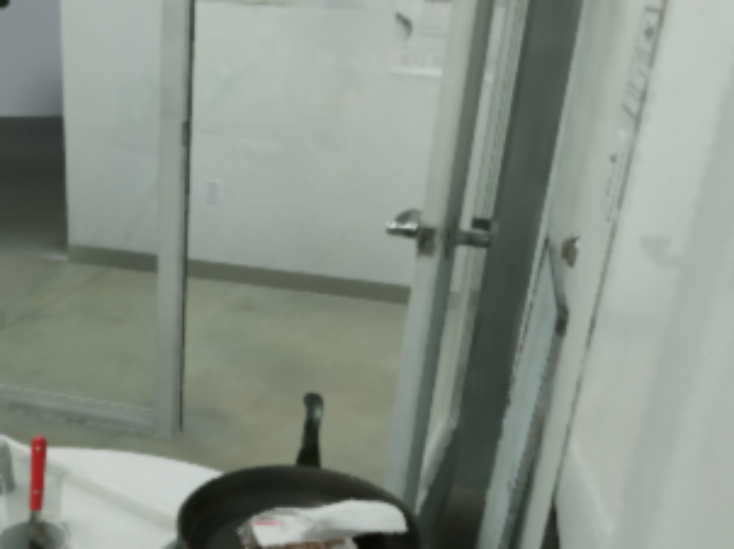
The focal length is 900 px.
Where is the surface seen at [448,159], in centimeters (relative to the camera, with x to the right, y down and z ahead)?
(12.7, -18.8, 157.0)

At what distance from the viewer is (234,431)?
298.8 centimetres

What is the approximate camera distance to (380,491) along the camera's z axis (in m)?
1.196

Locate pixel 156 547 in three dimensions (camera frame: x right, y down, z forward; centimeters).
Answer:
(-25.6, 33.5, 104.9)

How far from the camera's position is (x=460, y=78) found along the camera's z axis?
1.534 m

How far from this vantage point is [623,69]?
1.482 m

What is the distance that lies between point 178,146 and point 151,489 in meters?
1.561

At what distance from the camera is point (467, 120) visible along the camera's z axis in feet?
5.334

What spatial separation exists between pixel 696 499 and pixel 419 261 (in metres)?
0.986

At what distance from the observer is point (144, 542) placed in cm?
109.6

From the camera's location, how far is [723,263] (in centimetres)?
71.5

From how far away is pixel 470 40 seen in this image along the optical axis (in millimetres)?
1516

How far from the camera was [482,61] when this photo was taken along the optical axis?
166.5 centimetres

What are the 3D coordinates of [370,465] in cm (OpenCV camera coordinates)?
(0.9, 61.3, 287.6)
